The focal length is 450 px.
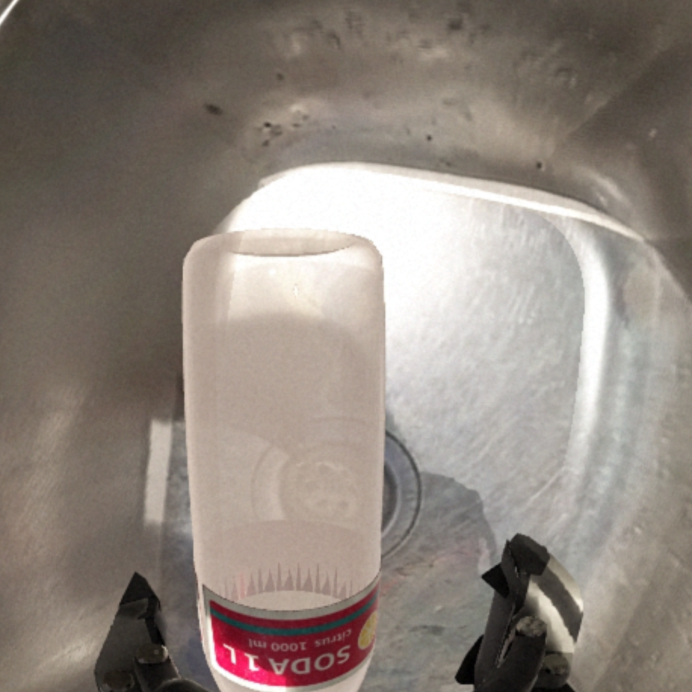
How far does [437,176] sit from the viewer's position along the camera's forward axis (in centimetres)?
21.3

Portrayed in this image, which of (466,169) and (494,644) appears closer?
(494,644)

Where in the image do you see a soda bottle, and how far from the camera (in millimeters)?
(299,496), 145 millimeters

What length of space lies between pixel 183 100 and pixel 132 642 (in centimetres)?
18.3

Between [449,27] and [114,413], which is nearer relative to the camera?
[449,27]

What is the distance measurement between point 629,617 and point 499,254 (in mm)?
192

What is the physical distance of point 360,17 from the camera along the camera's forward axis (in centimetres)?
12.1

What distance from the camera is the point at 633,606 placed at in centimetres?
16.0

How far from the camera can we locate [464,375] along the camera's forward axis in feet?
0.731

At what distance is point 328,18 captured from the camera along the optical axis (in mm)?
123

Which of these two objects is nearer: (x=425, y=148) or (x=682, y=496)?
(x=682, y=496)

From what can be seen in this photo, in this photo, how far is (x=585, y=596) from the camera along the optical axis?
201 millimetres

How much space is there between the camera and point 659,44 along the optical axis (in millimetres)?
97

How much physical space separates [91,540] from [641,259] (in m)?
0.291

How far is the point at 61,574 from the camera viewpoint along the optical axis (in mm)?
138

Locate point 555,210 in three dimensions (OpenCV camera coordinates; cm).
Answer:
(11.2, -6.8, 21.4)

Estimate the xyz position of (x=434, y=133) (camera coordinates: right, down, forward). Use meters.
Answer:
(0.045, -0.100, 0.198)

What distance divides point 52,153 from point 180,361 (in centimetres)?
12.9
